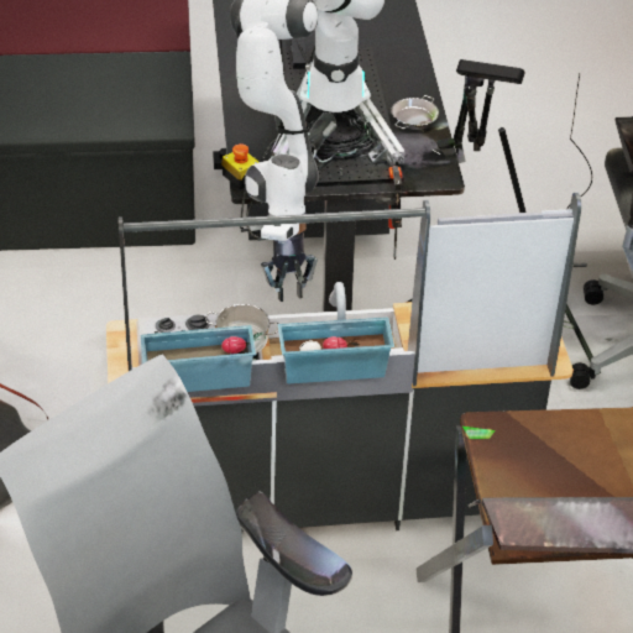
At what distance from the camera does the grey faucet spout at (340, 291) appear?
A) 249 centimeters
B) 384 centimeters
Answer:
B
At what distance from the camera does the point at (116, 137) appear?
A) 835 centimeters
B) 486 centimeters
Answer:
B
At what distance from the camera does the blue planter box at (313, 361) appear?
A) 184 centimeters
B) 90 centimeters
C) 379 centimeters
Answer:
C
